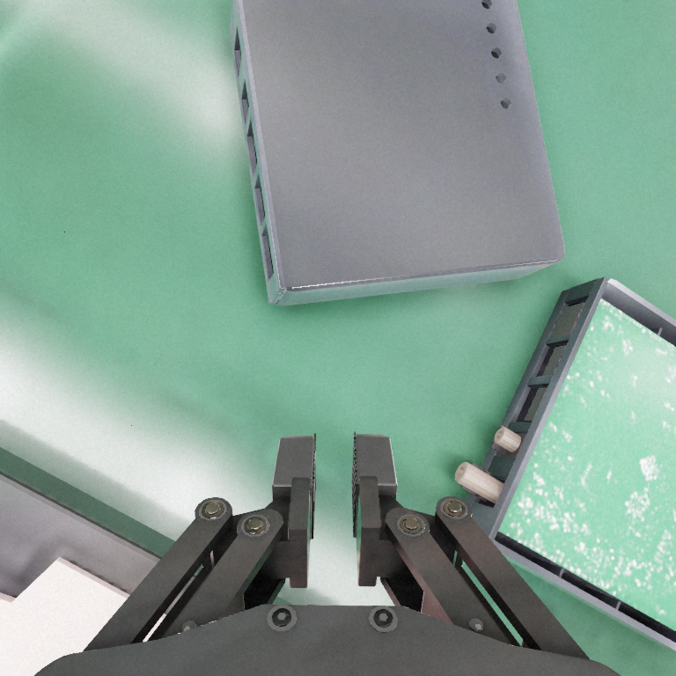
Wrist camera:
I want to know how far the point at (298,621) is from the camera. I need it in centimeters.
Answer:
9.6
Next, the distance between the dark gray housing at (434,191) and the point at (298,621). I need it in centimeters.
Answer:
15.7
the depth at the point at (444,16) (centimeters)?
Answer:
22.2
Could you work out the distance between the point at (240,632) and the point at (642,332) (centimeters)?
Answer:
20.0
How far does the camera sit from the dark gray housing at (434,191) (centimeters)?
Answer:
21.1
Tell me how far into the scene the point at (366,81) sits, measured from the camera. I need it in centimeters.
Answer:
21.1
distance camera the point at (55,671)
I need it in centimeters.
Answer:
8.8
